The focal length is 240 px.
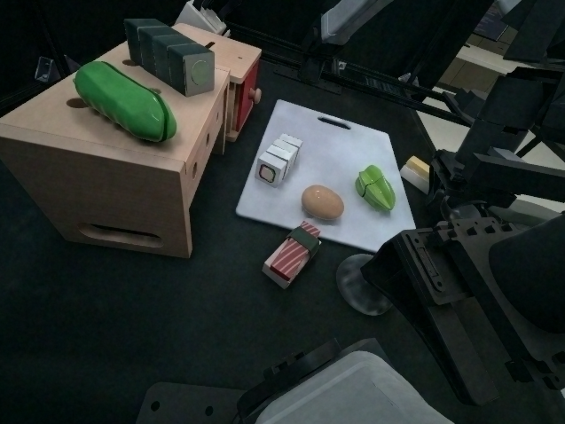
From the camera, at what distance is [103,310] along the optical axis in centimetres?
21.7

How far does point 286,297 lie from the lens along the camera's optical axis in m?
0.266

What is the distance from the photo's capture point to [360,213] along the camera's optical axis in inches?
14.63

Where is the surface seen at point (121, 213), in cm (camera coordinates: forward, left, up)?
(20.9, 13.9, -0.1)

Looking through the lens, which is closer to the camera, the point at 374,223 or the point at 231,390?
the point at 231,390

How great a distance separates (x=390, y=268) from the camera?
200 mm

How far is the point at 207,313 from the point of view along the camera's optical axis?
0.775 feet

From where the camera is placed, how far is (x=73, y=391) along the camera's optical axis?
180mm

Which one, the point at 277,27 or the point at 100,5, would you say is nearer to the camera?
the point at 100,5

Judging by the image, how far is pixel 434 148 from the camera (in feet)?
1.988

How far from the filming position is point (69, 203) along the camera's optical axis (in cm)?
20.2

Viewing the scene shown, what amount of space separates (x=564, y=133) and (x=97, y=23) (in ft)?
2.339

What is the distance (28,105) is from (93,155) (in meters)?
0.073

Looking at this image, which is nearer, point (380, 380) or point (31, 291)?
point (380, 380)

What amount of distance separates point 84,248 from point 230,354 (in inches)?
7.14

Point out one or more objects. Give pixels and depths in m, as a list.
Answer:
- white block (274, 170): 0.340 m
- light green toy vegetable (386, 199): 0.363 m
- green toy pea pod (142, 114): 0.162 m
- dark green block (165, 50): 0.218 m

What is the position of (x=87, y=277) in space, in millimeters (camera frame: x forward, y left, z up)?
(232, 186, -62)

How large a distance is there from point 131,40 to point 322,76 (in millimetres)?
605
